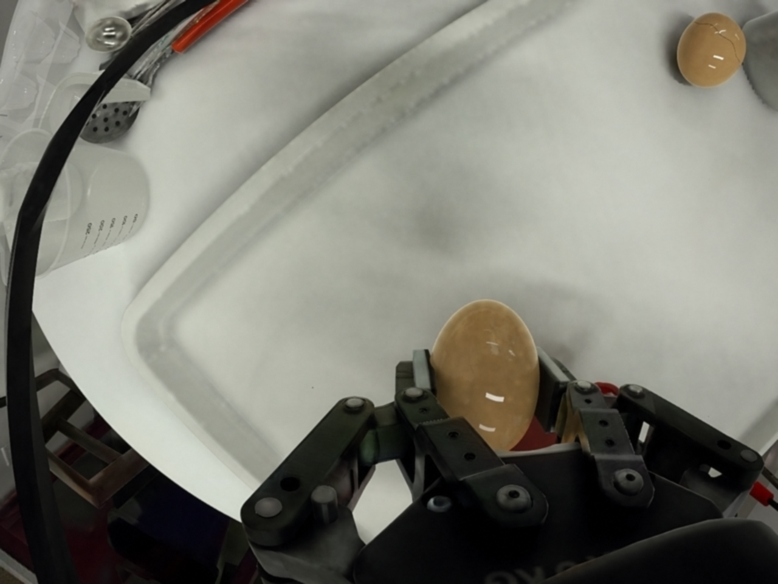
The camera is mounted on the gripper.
Distance from the end of the fingers to the ladle, please.
32.1 cm.
Distance from the end of the fingers to the egg located at [696, 57], please.
23.6 cm.
